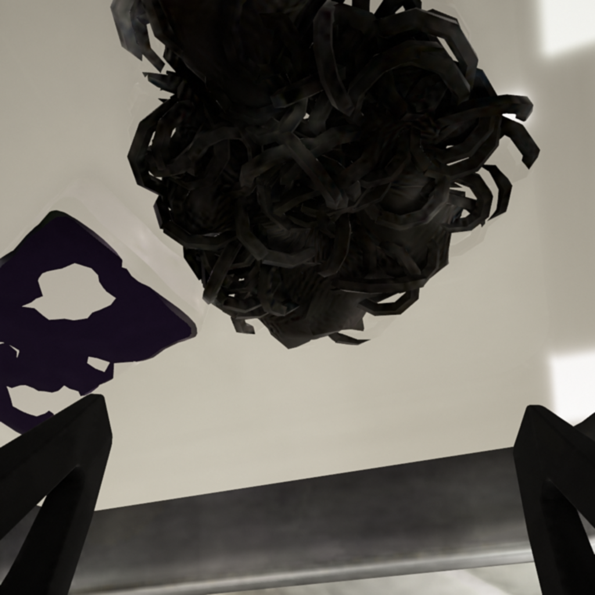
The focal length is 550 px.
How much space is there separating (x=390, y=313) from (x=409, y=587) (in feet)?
0.815

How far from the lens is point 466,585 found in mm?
339

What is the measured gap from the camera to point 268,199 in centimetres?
14.7

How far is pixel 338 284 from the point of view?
0.534ft

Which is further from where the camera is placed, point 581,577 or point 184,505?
point 184,505

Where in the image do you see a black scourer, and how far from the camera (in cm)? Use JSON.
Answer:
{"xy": [390, 223], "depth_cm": 15.4}

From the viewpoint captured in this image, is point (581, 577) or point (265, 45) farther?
point (265, 45)

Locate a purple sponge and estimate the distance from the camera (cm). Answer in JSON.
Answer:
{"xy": [113, 340], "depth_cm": 19.9}

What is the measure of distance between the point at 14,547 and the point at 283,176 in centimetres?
23.7

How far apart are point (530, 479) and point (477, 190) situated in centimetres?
7.6

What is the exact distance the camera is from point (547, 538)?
0.332 feet

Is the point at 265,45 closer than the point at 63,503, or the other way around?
the point at 63,503

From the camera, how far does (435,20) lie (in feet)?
0.397

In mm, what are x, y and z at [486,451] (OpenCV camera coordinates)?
(78, 63, 227)

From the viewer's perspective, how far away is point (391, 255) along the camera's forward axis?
0.163 meters

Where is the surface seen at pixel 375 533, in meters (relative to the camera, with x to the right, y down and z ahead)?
(0.031, 0.096, 0.223)

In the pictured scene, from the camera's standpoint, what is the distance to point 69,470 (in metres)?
0.101

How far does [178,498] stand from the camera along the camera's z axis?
0.869 feet

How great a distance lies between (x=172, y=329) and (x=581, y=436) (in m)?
0.137
